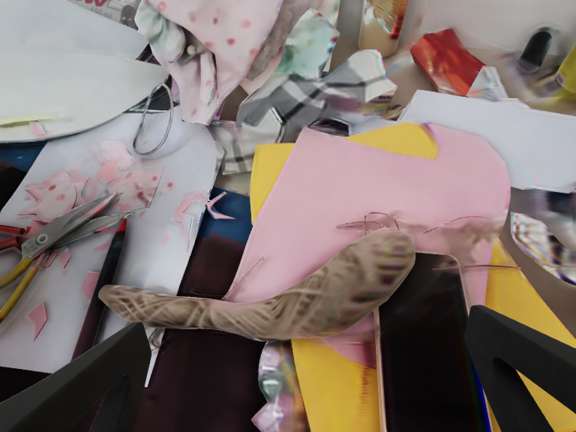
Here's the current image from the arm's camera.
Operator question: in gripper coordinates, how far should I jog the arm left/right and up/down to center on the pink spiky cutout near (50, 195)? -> left 9.9 in / down 2.4 in
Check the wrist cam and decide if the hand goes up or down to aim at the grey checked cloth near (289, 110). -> up
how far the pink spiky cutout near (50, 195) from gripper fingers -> 14.3 in
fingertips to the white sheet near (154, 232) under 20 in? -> yes
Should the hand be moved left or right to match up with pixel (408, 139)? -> right
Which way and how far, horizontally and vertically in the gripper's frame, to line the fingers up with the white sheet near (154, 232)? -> left 5.2 in / down 3.3 in
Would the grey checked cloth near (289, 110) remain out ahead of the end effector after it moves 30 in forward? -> no
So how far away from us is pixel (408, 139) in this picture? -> 15.2 in
